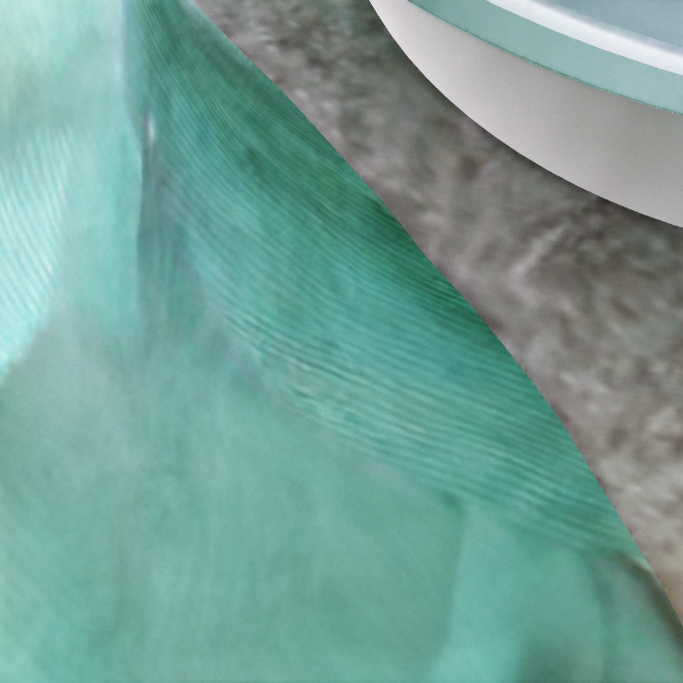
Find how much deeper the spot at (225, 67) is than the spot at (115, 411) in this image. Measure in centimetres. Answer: 12.8
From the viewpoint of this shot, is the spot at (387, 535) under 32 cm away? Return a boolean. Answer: false
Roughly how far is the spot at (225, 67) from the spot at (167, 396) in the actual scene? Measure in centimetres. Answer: 13.6
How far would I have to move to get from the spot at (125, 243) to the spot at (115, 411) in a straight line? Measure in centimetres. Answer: 4.7
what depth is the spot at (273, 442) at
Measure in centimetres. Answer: 59.8
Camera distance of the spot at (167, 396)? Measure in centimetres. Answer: 58.3
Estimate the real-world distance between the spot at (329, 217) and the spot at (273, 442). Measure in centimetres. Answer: 8.9
